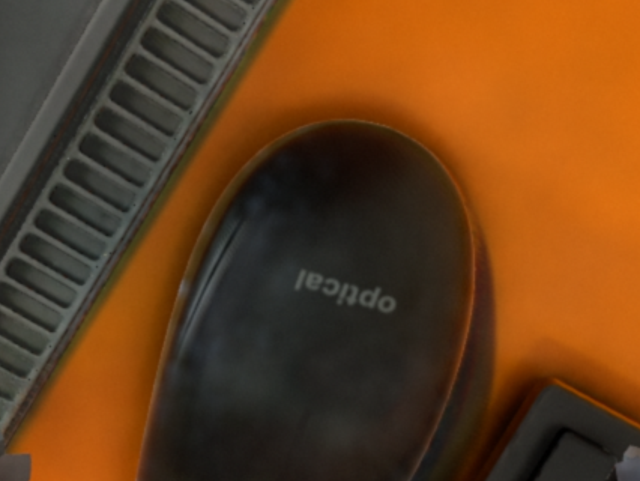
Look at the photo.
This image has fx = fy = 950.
> Tell me how far into the scene the black computer mouse at <331, 298> sits, measured from the camera.
About 18.1 centimeters.
> From the camera, how far is pixel <467, 266>?
About 19.6 centimeters.
> Looking at this photo, what's the depth of pixel <33, 93>?
About 20.3 centimeters.
> What depth would a depth sensor at the camera report for pixel <146, 444>?
About 20.4 centimeters.
